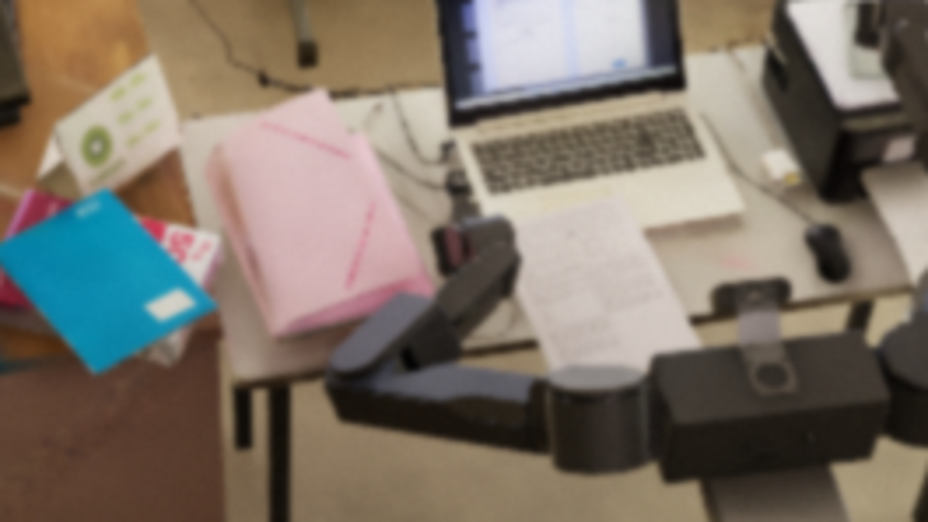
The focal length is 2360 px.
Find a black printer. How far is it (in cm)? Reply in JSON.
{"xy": [849, 131], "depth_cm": 334.3}
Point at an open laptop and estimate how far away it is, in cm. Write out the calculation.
Position in the image: (586, 33)
Edge pixels: (444, 113), (686, 74)
Apparent span = sqrt((686 - 444)^2 + (113 - 74)^2) = 245 px
True span ≈ 38.5 cm
Depth = focal length * true span / apparent span = 2360 * 38.5 / 245 = 370.9 cm
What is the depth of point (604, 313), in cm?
334.2
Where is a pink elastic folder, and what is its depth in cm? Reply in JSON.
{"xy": [260, 180], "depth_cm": 337.4}
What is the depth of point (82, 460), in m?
3.473
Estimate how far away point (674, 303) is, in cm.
335.4
